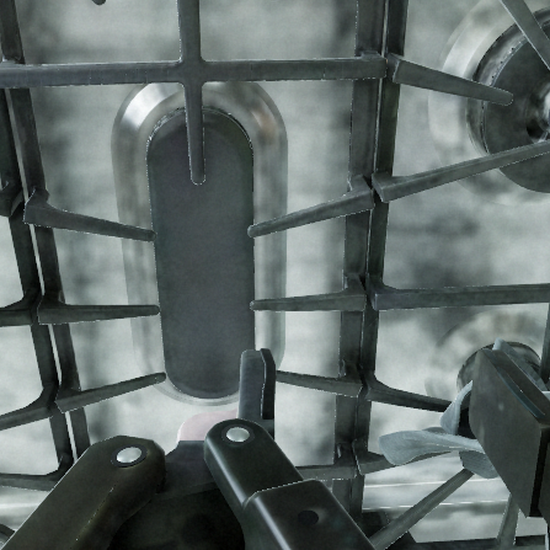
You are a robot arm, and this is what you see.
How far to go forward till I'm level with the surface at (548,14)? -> Around 27.6 cm to go.
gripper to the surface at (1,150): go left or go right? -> Left for the surface at (1,150).
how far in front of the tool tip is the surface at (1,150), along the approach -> Estimated 24.8 cm.
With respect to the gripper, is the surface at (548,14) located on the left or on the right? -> Should be right.
